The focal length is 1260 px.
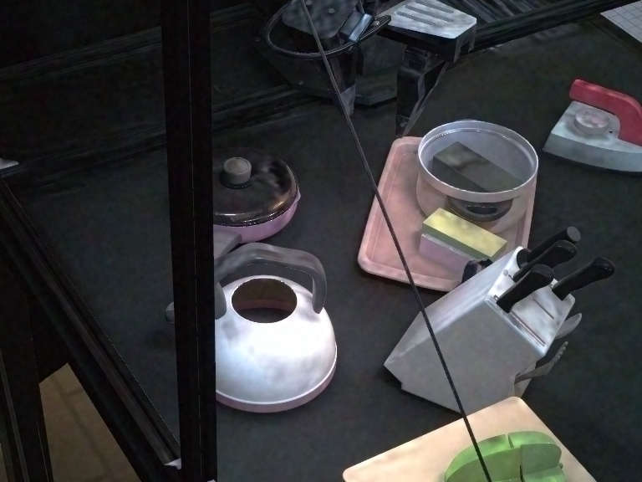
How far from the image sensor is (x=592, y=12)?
4.964 feet

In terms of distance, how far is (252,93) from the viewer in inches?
53.68

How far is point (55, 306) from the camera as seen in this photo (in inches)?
43.09

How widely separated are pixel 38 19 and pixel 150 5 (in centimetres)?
14.7

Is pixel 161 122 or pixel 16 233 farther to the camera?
pixel 161 122

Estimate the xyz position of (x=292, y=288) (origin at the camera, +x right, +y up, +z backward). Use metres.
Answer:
(-0.024, -0.039, -1.032)

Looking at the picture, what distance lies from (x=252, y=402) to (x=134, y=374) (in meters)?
0.11

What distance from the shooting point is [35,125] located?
1303 mm

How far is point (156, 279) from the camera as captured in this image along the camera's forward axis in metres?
1.13

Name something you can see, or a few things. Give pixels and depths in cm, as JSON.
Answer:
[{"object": "toy fork", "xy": [545, 370], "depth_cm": 95.6}, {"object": "white kettle", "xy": [269, 313], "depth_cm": 110.3}, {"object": "toy knife", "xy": [547, 275], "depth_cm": 89.8}, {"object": "frying pan", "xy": [220, 234], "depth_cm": 113.8}]

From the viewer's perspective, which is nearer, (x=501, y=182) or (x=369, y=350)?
(x=369, y=350)

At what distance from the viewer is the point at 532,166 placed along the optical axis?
47.09 inches

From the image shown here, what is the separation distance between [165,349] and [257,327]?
4.34 inches

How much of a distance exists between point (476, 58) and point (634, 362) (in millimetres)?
479

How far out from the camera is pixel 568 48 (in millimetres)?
1457

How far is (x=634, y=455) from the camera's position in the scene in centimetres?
100.3

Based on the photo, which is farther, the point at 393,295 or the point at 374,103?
the point at 374,103

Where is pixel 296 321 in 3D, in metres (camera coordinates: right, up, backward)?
(-0.020, -0.064, -1.008)
